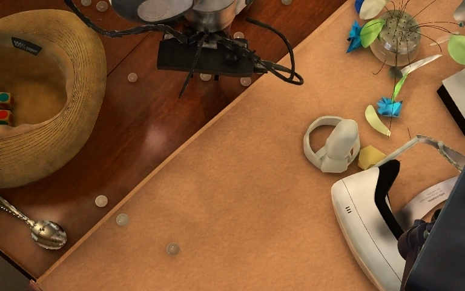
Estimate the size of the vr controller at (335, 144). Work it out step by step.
Real size: about 9.3 cm
Endpoints: (303, 144), (360, 144)
Size in pixels = 360 - 303 = 57 px
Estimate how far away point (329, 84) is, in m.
0.922
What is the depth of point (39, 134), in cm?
74.4
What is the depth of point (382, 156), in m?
0.828
